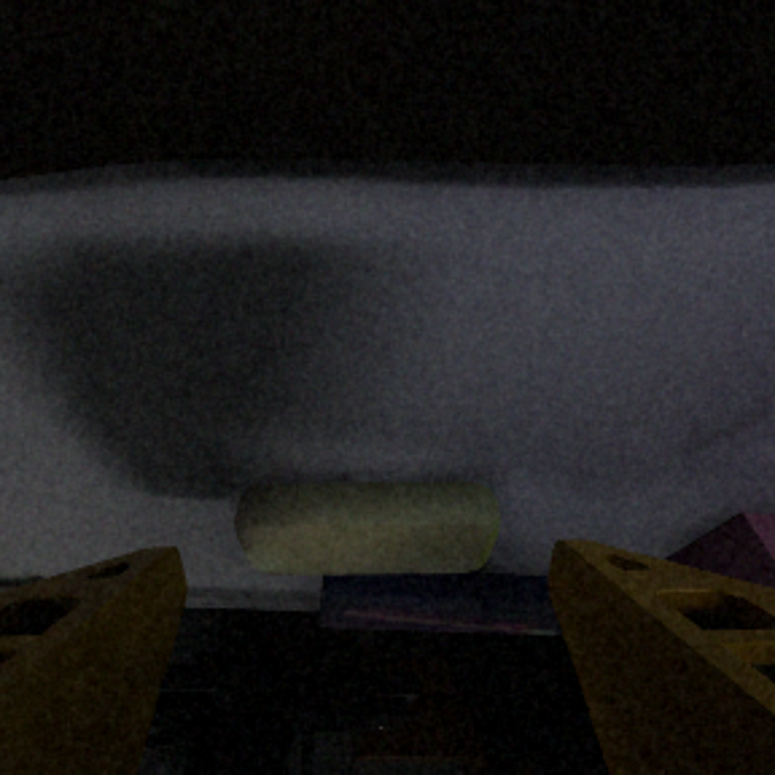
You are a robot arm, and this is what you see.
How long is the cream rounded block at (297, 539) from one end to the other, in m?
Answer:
approx. 0.057 meters
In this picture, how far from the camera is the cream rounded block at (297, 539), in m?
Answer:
approx. 0.097 meters
